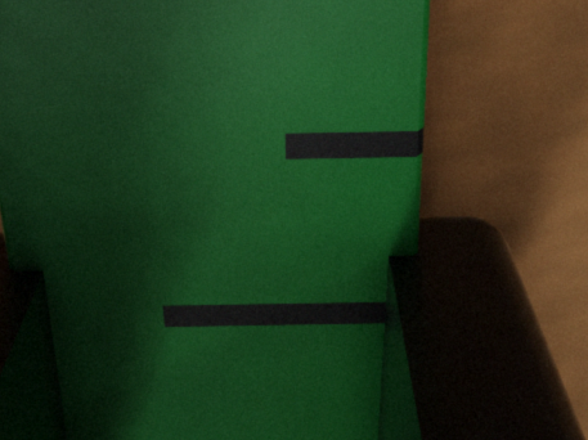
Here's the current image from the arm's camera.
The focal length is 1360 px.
point (318, 302) distance from lens = 6cm
point (566, 178) distance from lens = 8cm
point (340, 429) distance from lens = 7cm
point (31, 251) distance from lens = 6cm
point (178, 326) distance from lens = 7cm
point (496, 254) distance from lens = 6cm
range to point (547, 71) = 8cm
